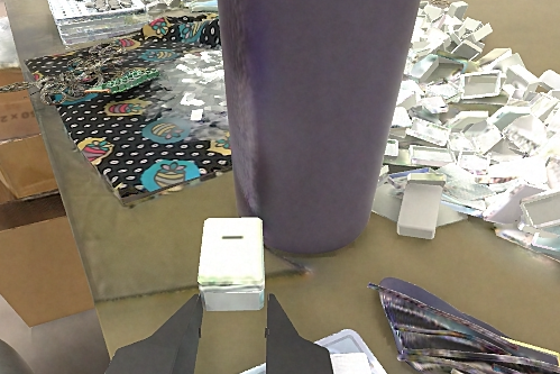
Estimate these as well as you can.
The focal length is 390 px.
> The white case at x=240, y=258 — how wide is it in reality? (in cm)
1.8 cm
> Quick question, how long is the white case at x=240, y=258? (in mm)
29 mm
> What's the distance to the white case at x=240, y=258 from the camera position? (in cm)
10.9 cm
